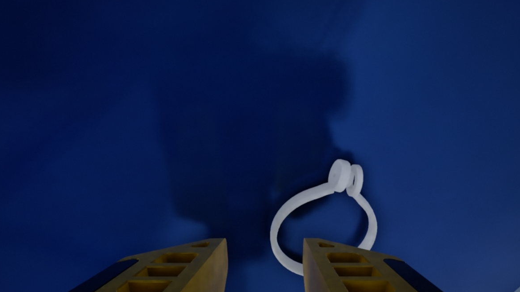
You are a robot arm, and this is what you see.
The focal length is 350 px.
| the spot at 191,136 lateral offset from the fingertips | 25 millimeters to the left. |
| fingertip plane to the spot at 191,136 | 7 millimeters. |
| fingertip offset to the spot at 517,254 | 118 millimeters to the right / 21 millimeters down / 26 millimeters forward. |
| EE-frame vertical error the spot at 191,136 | 43 millimeters up. |
